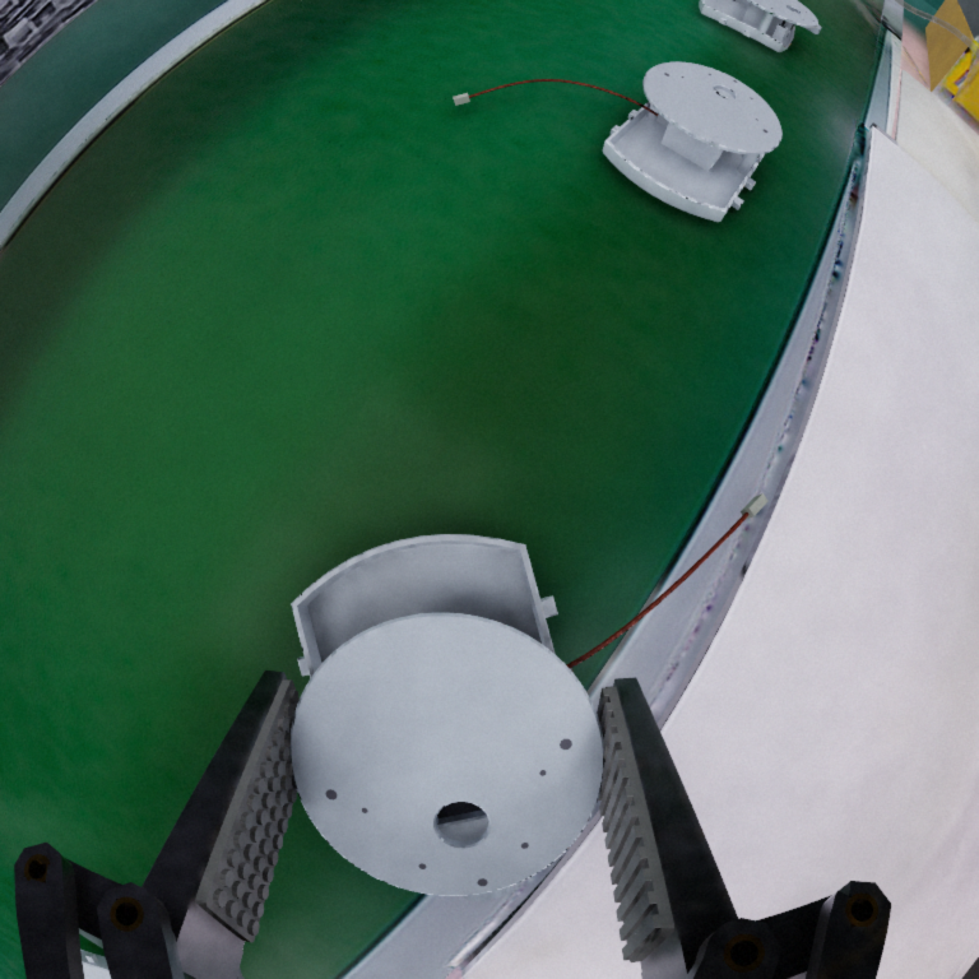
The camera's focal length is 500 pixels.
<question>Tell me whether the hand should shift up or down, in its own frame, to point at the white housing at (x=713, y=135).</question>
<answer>up</answer>
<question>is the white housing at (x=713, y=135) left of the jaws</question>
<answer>no</answer>
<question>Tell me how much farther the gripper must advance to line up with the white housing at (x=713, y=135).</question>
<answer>11.8 centimeters</answer>
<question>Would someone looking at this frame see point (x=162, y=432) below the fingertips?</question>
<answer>no</answer>
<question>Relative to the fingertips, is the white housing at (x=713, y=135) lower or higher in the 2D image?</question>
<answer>higher</answer>
